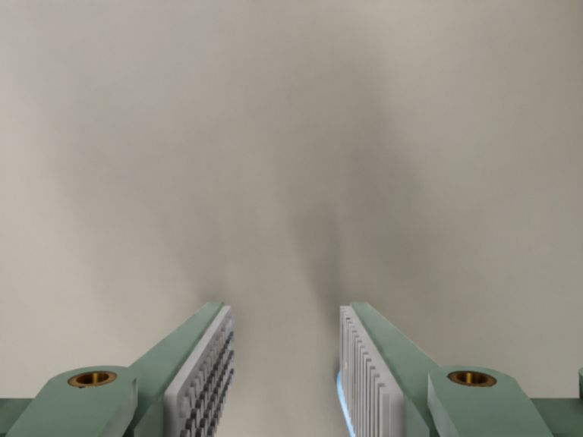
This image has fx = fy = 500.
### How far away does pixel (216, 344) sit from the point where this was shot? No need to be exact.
Close to 11 centimetres.

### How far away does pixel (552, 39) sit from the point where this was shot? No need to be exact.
Close to 17 centimetres.

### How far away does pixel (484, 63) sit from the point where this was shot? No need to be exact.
Close to 17 centimetres.

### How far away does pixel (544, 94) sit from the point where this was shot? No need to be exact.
Close to 17 centimetres.

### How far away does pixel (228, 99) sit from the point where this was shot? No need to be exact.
Close to 17 centimetres.

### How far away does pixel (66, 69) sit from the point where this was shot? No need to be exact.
Close to 17 centimetres.

